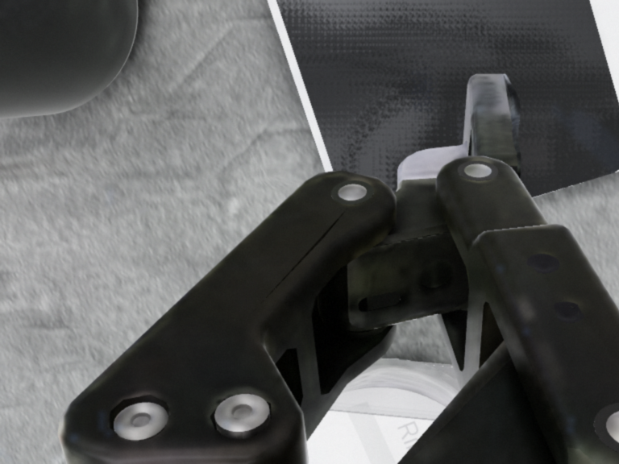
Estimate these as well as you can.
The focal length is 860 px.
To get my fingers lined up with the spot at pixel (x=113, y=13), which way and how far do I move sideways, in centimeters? left by 13.3 cm
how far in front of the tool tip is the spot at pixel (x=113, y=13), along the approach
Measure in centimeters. approximately 12.7 cm
